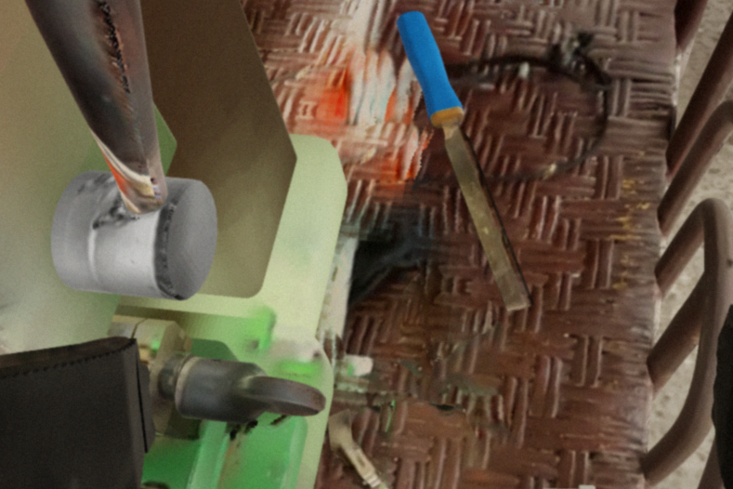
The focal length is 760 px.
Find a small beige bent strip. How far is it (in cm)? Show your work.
Position in the image: (373, 477)
Endpoints: (332, 414), (365, 480)
Size in pixels = √((365 − 332)² + (480 − 414)²) = 74 px
Physical size ≈ 3.9 cm
Distance from the camera = focal length × physical size ÷ size in pixels = 760 × 3.9 ÷ 74 = 40.1 cm
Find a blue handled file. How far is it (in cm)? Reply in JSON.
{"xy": [421, 41], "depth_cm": 53.2}
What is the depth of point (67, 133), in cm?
21.3
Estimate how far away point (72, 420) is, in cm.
6.5
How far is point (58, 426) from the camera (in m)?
0.063
